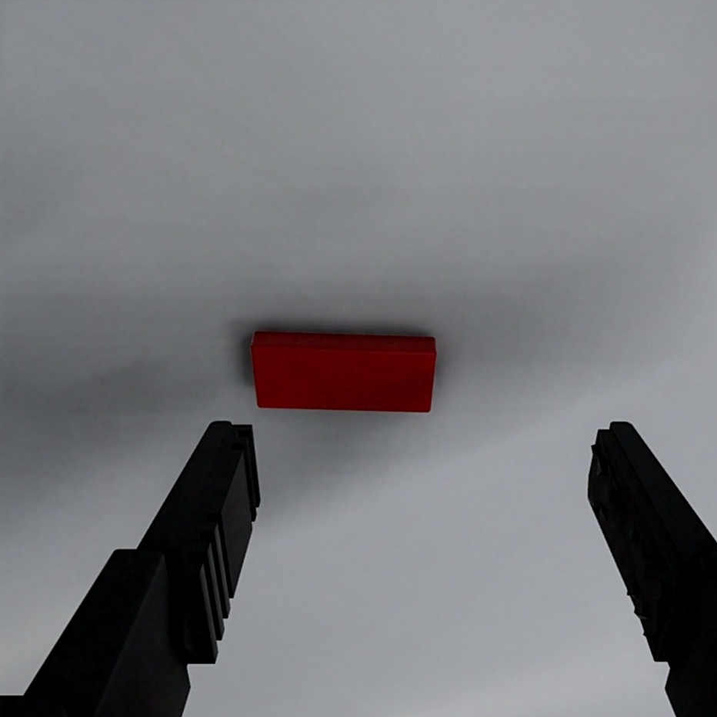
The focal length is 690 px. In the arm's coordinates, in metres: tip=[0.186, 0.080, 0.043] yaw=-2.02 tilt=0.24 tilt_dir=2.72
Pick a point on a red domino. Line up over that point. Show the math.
Red domino: at (348, 381)
Spot straight below the gripper: (412, 302)
Offset right in the picture ≈ -0.015 m
Offset up in the picture ≈ -0.019 m
Picture right, in the arm's axes = (cos(yaw), sin(yaw)) = (cos(-2.02), sin(-2.02)) = (-0.434, -0.901)
Picture up, in the arm's axes = (-sin(yaw), cos(yaw)) = (0.901, -0.434)
Move = offset right × picture right + offset up × picture up = -0.015 × (-0.434, -0.901) + (-0.019) × (0.901, -0.434) = (-0.011, 0.022) m
New position = tip + move = (0.186, 0.080) + (-0.011, 0.022) = (0.175, 0.102) m
Distance to move = √((-0.011)² + 0.022²) = 0.025 m
Already lined up (within 0.02 m)? 0.025 ≥ 0.02, so no
